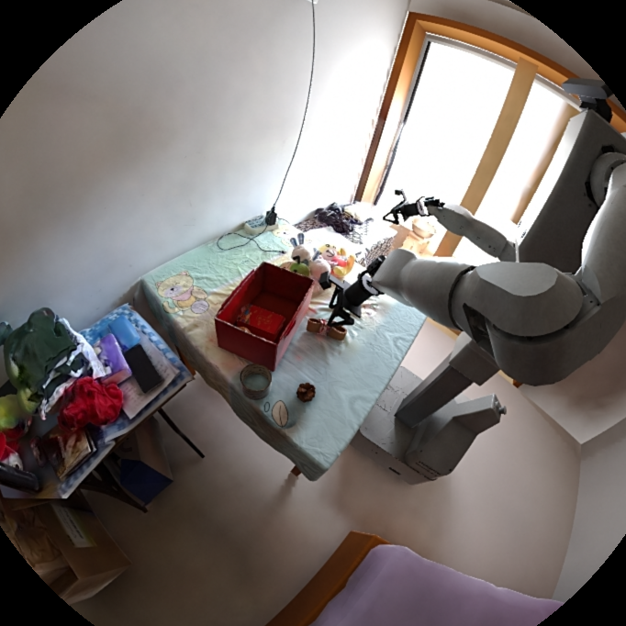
* **lens-to-red cloth near (91, 408) distance:** 43.2 cm
* **farther from viewpoint the point at (171, 388) vs the large red cardboard box near (273, 289):** the large red cardboard box near (273, 289)
* **the books near (66, 454) z distance from camera:** 36.3 cm
* **line length the large red cardboard box near (273, 289) to the point at (343, 259):** 32.4 cm
* **the point at (343, 259) camera depth:** 101.4 cm
* **camera-to-paper sheets near (134, 397) distance:** 54.2 cm
